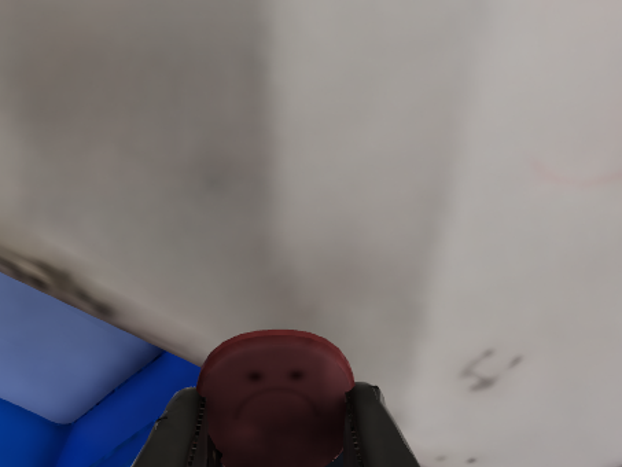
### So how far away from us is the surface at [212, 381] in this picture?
The depth is 3.6 in.

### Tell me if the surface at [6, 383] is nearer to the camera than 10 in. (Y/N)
N

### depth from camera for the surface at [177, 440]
About 3.3 in.

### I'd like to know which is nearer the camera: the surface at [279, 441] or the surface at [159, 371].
The nearer one is the surface at [279, 441].

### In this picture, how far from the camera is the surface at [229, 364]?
3.6 in, roughly.

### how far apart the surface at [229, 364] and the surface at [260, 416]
roughly 0.5 in

